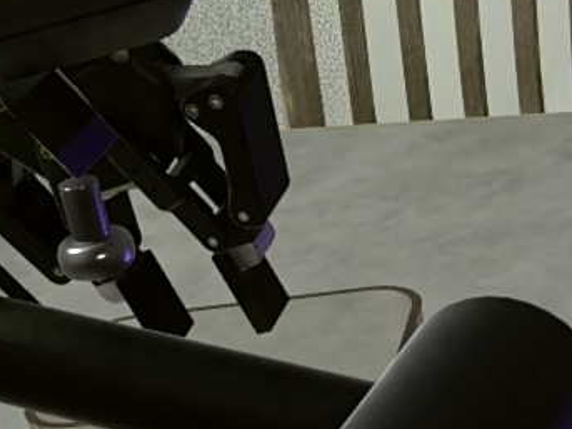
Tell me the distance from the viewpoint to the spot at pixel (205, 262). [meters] 1.27 m
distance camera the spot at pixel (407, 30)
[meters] 1.82 m
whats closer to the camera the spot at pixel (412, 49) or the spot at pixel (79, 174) the spot at pixel (79, 174)
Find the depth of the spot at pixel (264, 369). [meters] 0.36 m
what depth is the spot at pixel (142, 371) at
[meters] 0.36 m
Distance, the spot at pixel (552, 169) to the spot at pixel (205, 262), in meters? 0.25 m
